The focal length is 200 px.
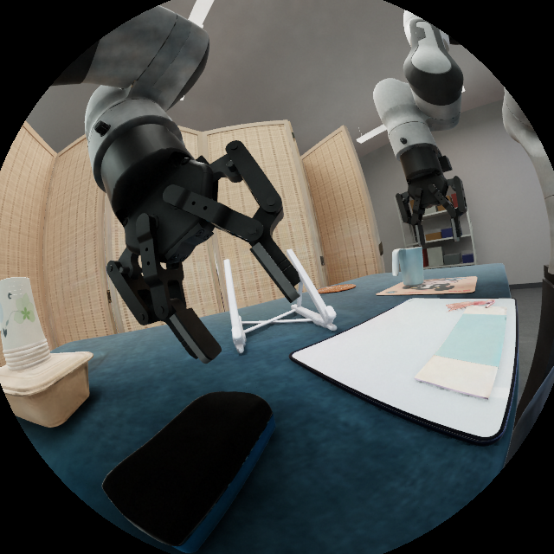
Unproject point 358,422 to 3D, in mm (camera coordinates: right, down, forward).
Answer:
(52, 93, 100)

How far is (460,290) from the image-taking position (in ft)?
0.989

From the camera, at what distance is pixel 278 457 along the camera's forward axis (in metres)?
0.084

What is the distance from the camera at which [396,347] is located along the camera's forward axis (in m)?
0.180

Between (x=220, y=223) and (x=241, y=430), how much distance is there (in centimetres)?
11.3

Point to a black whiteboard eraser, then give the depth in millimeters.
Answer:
(197, 458), 61 millimeters

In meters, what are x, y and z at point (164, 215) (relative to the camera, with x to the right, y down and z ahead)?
(-0.073, -0.040, 0.115)

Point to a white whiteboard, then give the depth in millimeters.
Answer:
(393, 360), 157 millimeters

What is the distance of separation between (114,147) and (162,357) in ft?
0.967

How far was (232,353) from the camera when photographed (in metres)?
0.269

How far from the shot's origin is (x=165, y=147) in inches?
3.98

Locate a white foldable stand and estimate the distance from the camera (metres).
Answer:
(325, 313), 0.310 metres

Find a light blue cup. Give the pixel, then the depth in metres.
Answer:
[411,274], 0.468 metres

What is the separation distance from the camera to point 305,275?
1.253ft

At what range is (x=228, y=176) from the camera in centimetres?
11.8

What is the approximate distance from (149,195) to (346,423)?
0.203 m

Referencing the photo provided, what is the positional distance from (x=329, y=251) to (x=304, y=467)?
1.326m

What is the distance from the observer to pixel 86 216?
1.688 ft

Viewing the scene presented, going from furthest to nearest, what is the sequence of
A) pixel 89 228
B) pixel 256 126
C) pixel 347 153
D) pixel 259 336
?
1. pixel 347 153
2. pixel 256 126
3. pixel 89 228
4. pixel 259 336

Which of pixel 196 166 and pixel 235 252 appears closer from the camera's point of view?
pixel 196 166

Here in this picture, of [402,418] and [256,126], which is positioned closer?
[402,418]
